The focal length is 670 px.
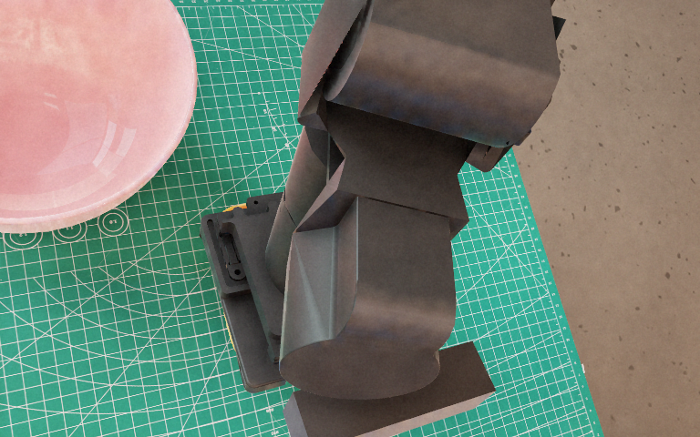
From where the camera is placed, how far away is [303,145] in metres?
0.270

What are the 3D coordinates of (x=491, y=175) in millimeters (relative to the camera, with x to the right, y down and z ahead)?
(126, -38, 596)

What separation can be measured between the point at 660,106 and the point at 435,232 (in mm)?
1740

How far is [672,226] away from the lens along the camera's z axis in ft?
5.406

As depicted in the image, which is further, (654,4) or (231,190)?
(654,4)

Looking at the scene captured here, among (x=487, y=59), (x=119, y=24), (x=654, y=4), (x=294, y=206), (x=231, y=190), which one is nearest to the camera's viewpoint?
(x=487, y=59)

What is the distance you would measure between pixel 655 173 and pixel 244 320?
1571 mm

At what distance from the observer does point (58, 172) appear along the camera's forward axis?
0.456 meters

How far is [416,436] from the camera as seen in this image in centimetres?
50.2

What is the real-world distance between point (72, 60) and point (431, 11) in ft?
1.161

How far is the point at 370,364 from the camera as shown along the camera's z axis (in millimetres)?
233

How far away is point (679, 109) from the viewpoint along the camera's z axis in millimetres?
1778

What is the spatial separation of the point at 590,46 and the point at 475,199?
4.358 ft

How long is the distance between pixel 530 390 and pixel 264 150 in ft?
0.948

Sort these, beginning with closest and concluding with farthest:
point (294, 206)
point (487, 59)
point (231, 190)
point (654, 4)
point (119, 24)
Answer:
point (487, 59) < point (294, 206) < point (119, 24) < point (231, 190) < point (654, 4)

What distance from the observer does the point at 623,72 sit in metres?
1.747

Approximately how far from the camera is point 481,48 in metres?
0.209

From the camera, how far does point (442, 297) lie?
21.6 centimetres

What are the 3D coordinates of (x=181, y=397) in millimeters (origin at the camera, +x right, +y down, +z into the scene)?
(-114, 121, 454)

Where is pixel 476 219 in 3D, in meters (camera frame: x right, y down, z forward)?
(0.108, 0.001, 0.576)

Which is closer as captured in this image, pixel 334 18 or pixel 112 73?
pixel 334 18

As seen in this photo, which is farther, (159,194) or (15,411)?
(159,194)

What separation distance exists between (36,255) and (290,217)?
238mm
